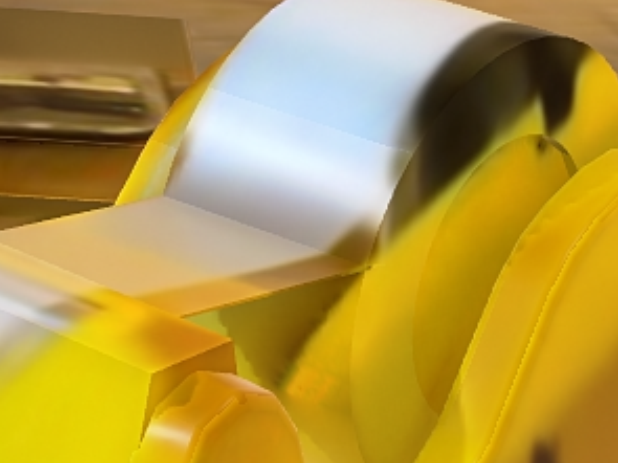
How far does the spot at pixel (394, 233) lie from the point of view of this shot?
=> around 288 mm
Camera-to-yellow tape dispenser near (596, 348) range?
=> around 295 mm
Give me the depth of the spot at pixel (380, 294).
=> around 289 mm
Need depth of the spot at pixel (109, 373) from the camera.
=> around 253 mm
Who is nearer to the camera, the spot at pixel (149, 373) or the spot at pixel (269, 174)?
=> the spot at pixel (149, 373)
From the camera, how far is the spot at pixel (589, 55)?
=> around 305 mm
